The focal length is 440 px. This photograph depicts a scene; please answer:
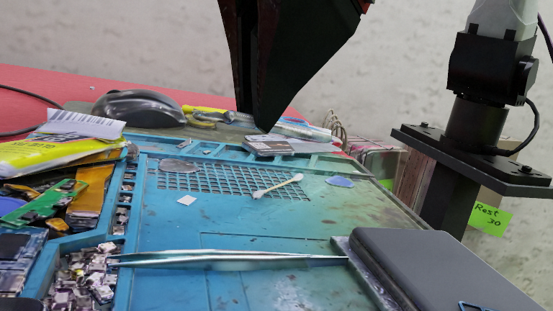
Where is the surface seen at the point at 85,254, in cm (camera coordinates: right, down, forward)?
(-9.3, 4.8, 21.4)

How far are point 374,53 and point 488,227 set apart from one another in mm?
426

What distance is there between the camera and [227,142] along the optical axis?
435 mm

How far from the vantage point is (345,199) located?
0.363m

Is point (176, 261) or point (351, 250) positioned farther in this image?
point (351, 250)

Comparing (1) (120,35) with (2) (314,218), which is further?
(1) (120,35)

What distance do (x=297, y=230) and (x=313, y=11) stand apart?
140 mm

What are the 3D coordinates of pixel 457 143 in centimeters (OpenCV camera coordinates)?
(21.8, -1.4, 53.0)

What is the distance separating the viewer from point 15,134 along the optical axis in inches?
14.23

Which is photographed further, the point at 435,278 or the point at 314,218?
the point at 314,218

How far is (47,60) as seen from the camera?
0.654 m

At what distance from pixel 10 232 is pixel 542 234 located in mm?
1081

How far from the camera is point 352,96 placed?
2.567 ft

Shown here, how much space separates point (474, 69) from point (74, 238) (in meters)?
0.448

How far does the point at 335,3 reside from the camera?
223 mm

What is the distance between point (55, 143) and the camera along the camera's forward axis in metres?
0.290

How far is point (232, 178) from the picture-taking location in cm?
35.9
